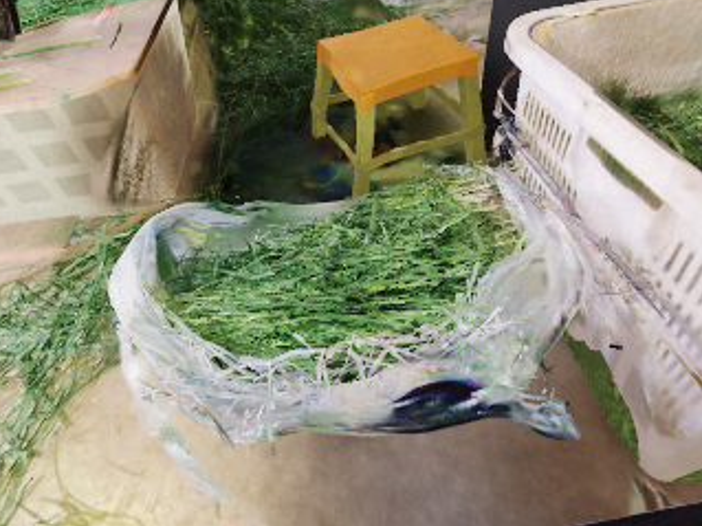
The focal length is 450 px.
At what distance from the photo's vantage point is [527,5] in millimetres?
679

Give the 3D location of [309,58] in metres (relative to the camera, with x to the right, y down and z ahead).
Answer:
(-0.117, -0.557, 1.156)

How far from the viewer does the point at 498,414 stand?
1.288ft

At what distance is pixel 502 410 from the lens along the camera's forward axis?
1.287 ft

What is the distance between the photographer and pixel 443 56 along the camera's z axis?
2.435ft

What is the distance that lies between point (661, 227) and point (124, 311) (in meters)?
0.58

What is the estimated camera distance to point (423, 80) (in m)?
0.73

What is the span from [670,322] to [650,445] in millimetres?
168

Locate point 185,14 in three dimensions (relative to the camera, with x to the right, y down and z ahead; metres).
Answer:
(-0.441, -0.662, 1.097)

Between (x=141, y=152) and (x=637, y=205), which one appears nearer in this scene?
(x=637, y=205)

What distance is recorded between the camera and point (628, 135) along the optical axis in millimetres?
356

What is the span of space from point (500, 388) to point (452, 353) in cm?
4.6

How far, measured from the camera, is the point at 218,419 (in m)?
0.48

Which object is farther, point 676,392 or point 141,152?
point 141,152

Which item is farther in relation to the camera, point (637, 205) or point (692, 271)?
point (637, 205)

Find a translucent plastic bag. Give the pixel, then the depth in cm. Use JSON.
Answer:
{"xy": [549, 291], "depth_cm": 40.5}

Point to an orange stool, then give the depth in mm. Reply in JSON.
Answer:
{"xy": [408, 51], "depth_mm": 768}

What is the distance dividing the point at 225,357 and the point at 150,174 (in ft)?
1.53

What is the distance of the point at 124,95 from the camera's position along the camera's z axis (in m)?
0.67
